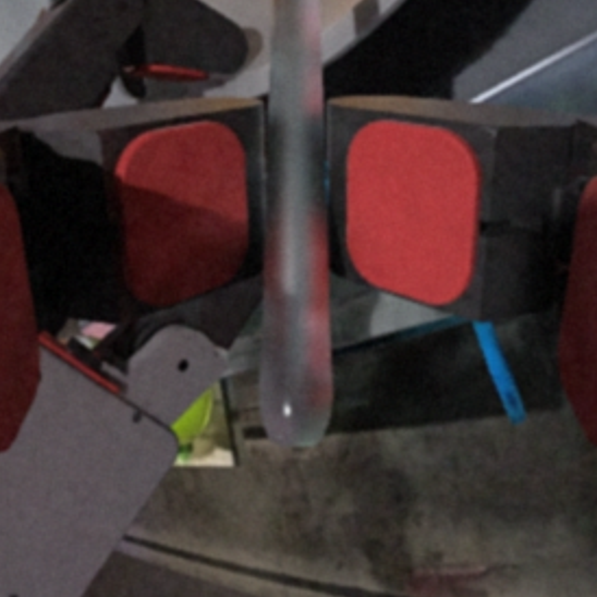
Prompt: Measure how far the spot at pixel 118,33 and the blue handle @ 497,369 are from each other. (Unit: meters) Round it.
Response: roughly 0.52m

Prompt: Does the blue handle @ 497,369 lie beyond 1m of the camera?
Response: nope

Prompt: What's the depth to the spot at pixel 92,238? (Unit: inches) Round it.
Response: roughly 5in

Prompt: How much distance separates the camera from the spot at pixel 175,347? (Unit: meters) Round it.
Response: roughly 0.29m

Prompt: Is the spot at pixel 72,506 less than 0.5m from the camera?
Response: yep

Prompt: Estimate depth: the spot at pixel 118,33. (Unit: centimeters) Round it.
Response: roughly 23cm

